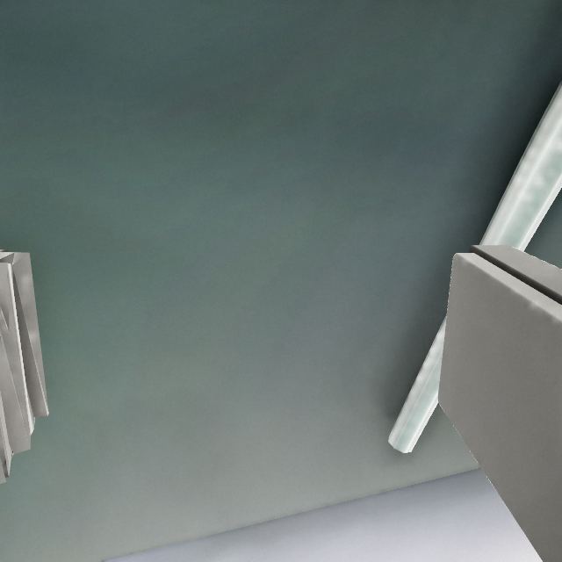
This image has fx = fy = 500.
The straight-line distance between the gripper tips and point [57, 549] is 11.7 cm.
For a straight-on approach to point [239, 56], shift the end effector 0.1 cm to the left and 4.6 cm up.
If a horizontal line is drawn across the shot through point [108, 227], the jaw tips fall below it.
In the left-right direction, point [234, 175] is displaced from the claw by 0.3 cm to the left.
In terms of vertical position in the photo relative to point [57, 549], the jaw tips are further up.
